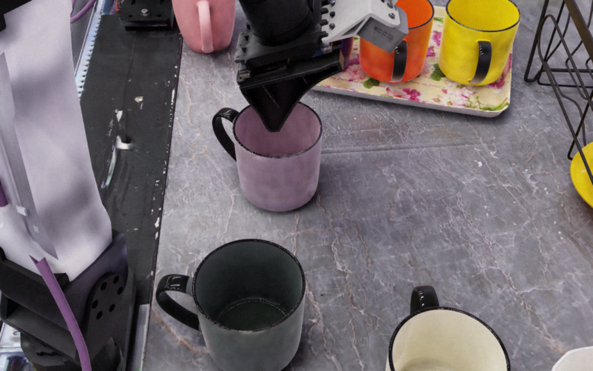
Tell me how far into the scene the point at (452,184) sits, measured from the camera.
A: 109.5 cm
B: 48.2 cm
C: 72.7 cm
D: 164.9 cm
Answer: C: 72.7 cm
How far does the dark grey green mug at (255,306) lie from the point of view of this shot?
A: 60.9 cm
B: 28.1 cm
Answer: A: 60.9 cm
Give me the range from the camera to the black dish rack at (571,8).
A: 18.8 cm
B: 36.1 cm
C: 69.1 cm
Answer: C: 69.1 cm
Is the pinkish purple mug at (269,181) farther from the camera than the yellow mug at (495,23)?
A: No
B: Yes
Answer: A: No
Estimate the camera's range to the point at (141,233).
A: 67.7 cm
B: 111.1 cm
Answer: A: 67.7 cm
